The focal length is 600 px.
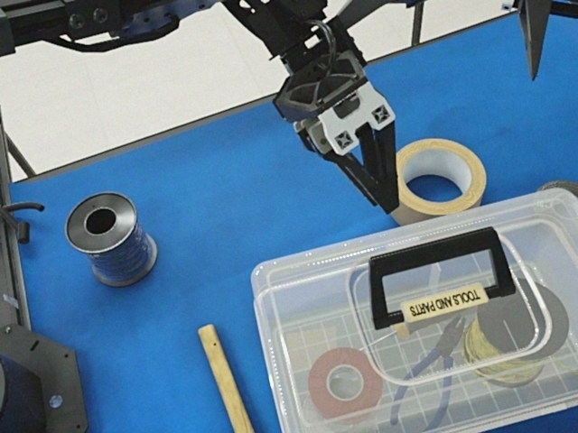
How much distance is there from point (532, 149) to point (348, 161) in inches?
16.69

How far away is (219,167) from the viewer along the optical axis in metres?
0.795

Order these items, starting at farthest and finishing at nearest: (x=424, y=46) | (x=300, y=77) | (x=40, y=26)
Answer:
1. (x=424, y=46)
2. (x=300, y=77)
3. (x=40, y=26)

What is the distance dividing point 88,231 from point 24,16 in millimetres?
343

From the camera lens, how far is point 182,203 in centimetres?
76.8

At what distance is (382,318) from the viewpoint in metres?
0.504

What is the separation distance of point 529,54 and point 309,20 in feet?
0.819

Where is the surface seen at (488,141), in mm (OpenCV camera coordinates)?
(258, -98, 778)

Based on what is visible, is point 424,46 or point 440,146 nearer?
point 440,146

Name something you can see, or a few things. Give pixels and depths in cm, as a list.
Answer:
- blue wire spool (118,261): 67.1 cm
- wooden mallet (209,345): 64.7 cm

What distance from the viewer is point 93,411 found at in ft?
2.062

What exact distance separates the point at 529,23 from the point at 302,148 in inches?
12.98

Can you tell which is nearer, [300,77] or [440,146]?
[300,77]

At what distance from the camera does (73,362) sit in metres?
0.631

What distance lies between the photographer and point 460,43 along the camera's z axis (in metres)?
0.881

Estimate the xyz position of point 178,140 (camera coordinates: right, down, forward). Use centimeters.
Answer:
(-15.3, -10.5, 82.8)

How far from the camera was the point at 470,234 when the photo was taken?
0.498 metres

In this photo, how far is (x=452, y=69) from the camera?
0.853m
